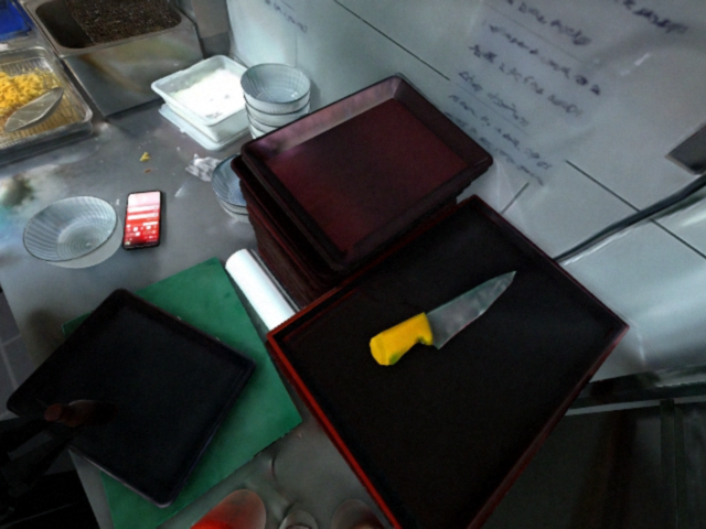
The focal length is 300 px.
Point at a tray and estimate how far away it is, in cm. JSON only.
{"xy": [498, 386], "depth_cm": 39.0}
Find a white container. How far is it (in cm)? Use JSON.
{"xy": [215, 116], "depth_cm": 81.6}
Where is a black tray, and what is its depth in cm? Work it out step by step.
Position in the image: (158, 353)
Edges: (63, 341), (213, 438)
Size in pixels = √((213 - 63)² + (438 - 341)²) = 179 px
Physical size ≈ 31.8 cm
Depth = focal length × physical size / size in pixels = 300 × 31.8 / 179 = 53.3 cm
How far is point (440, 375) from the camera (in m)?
0.389
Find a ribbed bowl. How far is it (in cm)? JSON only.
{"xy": [75, 245], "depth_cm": 61.2}
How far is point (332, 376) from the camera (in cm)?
37.5
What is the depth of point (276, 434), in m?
0.509
